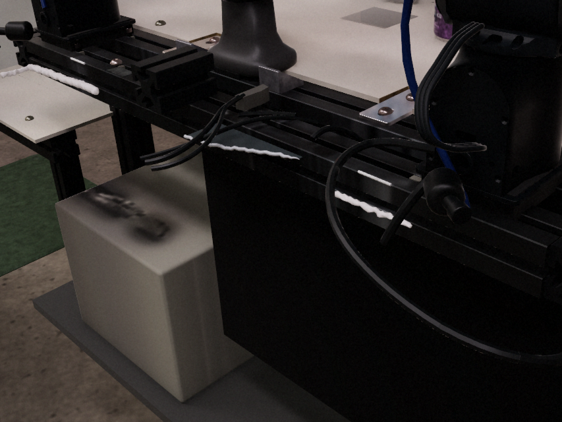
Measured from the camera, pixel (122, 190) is 99.4 centimetres away.
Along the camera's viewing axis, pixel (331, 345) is 71.4 centimetres out.
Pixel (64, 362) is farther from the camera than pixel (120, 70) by 80.6 centimetres.
